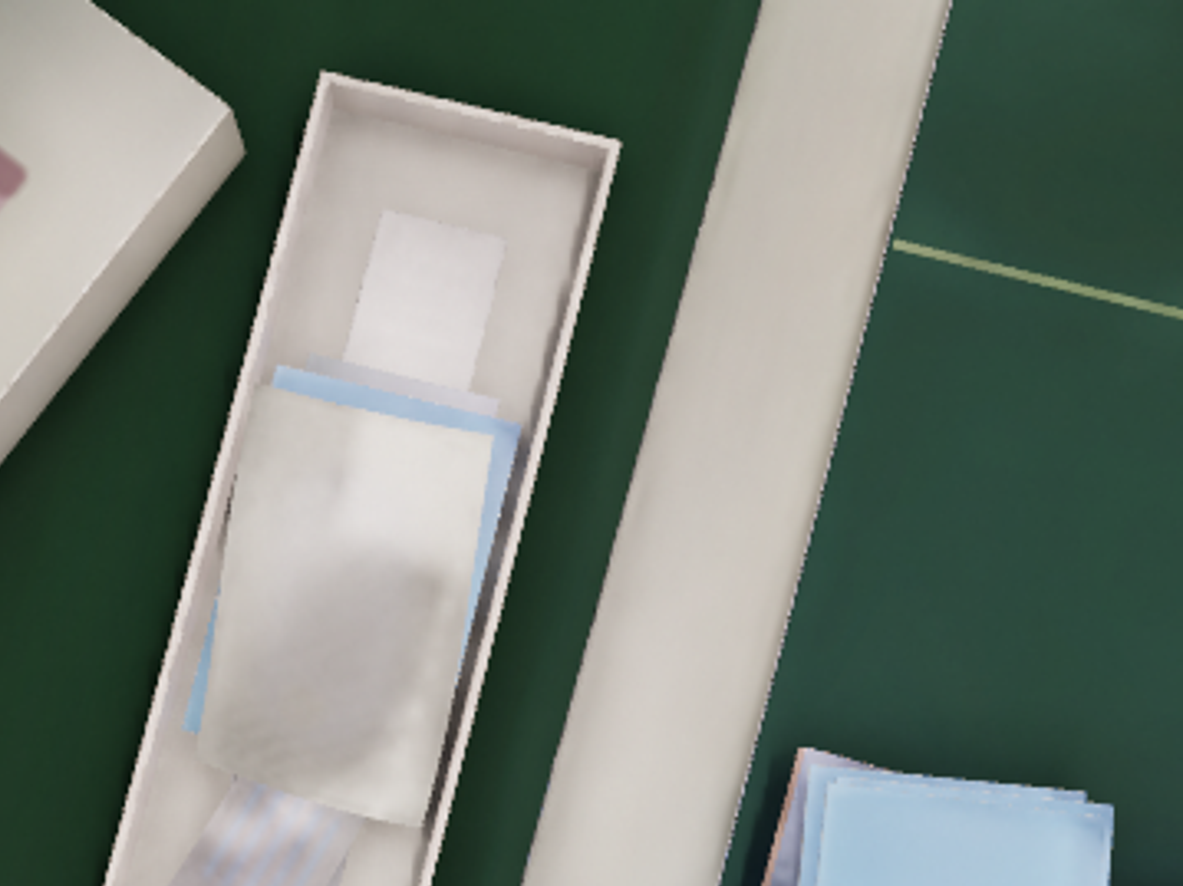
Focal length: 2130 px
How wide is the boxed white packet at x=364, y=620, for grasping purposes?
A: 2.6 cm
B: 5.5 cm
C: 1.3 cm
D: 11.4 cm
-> B
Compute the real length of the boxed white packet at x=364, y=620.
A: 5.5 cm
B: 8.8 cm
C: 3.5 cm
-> B
